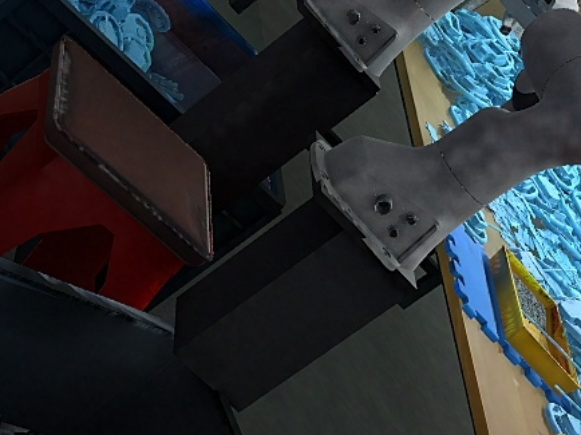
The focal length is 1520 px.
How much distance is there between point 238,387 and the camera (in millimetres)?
2150

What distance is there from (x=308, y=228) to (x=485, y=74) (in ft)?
3.74

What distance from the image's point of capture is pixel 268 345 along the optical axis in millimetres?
2114

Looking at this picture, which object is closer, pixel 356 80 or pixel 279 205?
pixel 356 80

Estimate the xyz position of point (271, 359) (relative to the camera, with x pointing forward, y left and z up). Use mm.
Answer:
(2126, 27, -199)

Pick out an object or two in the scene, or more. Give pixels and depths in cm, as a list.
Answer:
- yellow tray [550, 371]: 230.0 cm
- blue foam mat [479, 292]: 231.8 cm

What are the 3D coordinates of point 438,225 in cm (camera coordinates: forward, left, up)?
(202.1, -19.6, -1.1)

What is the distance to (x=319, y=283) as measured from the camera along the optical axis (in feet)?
6.77

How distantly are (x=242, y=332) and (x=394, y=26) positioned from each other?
693 mm

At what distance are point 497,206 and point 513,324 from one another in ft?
1.73

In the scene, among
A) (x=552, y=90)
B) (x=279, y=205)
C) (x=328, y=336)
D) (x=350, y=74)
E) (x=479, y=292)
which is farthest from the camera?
(x=279, y=205)

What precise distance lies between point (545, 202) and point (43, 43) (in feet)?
3.38

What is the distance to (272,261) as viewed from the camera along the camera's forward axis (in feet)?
6.89

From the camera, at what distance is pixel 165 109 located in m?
2.79

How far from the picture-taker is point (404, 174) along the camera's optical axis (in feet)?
6.60

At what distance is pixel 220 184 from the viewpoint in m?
2.68

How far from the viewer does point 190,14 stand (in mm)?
3353

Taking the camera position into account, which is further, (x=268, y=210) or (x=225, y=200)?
(x=268, y=210)
